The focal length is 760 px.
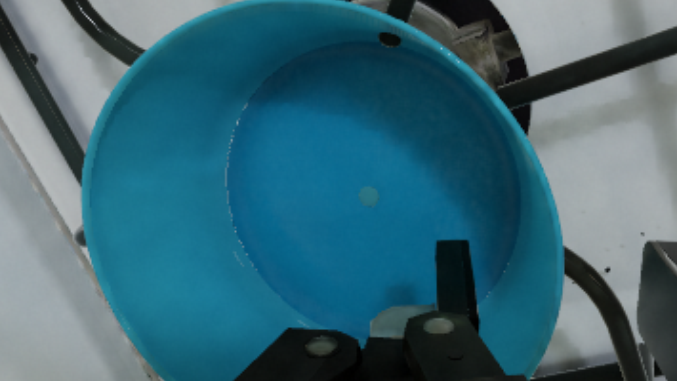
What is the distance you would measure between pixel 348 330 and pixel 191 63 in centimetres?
9.6

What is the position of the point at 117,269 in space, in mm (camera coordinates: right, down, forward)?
(-59, 21, 211)

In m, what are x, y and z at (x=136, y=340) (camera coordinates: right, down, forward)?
(-0.053, 0.040, 0.208)

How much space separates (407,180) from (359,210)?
0.018 meters

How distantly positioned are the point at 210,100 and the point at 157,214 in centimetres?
3.6

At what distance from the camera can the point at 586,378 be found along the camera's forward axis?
25.8 cm

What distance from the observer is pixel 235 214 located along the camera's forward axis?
242 millimetres

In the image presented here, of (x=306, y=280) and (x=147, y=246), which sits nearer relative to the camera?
(x=147, y=246)

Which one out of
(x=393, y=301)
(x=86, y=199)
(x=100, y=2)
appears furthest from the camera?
(x=100, y=2)

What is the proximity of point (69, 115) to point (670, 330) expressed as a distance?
228mm

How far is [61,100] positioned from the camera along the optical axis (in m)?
0.291

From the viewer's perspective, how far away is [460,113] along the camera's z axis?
209 millimetres

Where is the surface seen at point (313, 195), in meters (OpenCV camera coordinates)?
(-0.007, 0.001, 0.232)

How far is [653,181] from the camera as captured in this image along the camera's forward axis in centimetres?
24.9

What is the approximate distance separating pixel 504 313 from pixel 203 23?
109 millimetres

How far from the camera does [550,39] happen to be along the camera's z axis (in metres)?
0.241

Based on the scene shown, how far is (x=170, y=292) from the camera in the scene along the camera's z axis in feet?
0.730

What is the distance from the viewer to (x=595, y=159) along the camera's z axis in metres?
0.252

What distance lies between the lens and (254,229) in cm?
24.2

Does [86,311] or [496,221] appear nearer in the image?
[496,221]

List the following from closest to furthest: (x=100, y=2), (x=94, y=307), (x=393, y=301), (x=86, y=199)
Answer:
1. (x=86, y=199)
2. (x=393, y=301)
3. (x=100, y=2)
4. (x=94, y=307)

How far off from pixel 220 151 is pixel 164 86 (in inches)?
1.52

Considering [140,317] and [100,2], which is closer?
[140,317]
